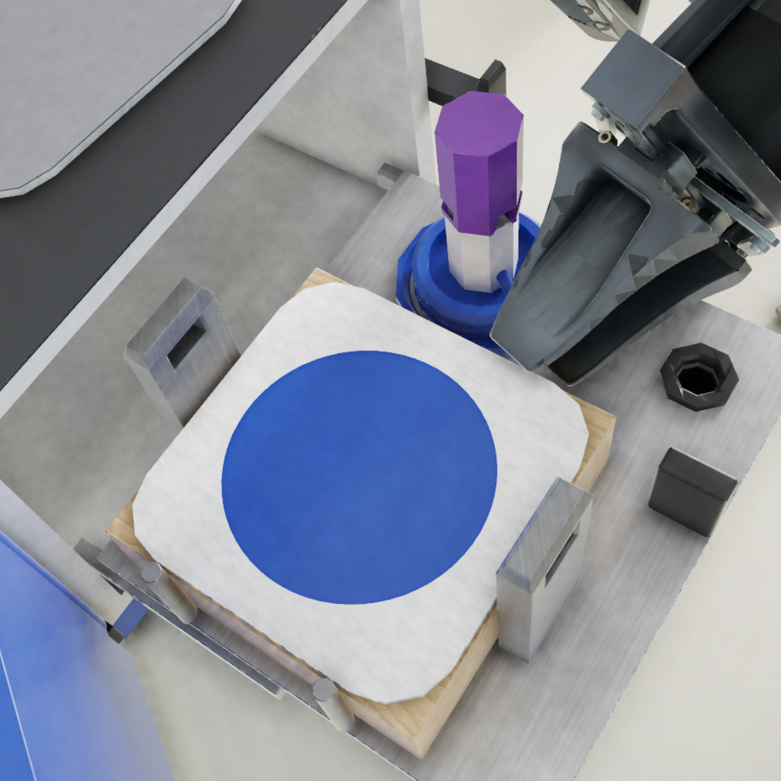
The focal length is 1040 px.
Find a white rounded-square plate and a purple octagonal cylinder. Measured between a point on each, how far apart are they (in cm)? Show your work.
White rounded-square plate: pixel (380, 447), depth ≈ 34.8 cm
Purple octagonal cylinder: pixel (490, 138), depth ≈ 33.4 cm
Difference across the image ≈ 10.5 cm
Depth difference = 34.8 − 33.4 = 1.4 cm
Total distance = √(difference across the image² + depth difference²) = √(10.5² + 1.4²) = 10.6 cm
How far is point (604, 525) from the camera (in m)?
0.36
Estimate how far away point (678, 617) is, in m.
0.41
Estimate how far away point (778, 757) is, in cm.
37.7
